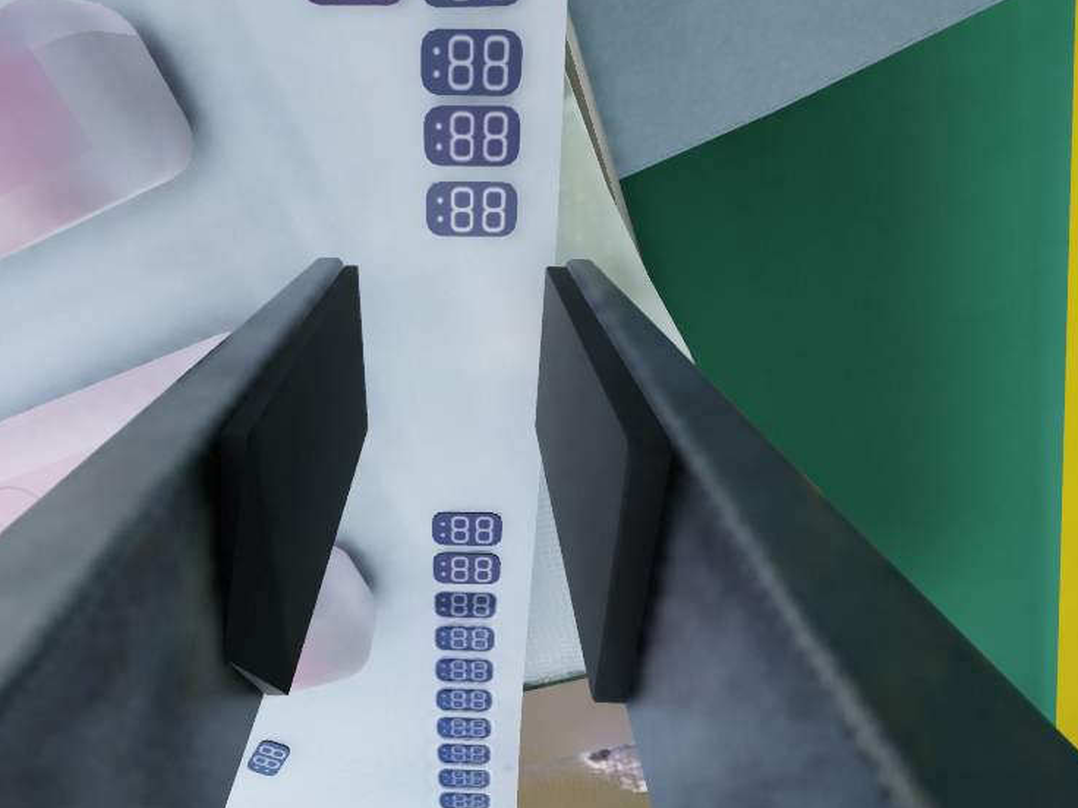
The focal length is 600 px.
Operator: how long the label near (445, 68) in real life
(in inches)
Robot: 0.7 in.
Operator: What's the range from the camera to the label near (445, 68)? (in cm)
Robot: 10.7 cm.
